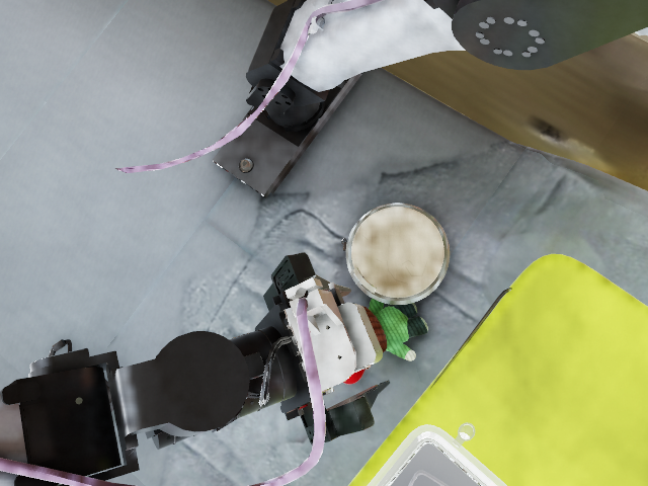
Less than 38 centimetres between the lens and the beige round container @ (401, 245)? (yes/no) Answer: no
Distance of the point at (49, 359) from the lens in centimeters? Answer: 38.7
depth check: the point at (148, 404) vs the point at (534, 323), which is farther Answer: point at (534, 323)
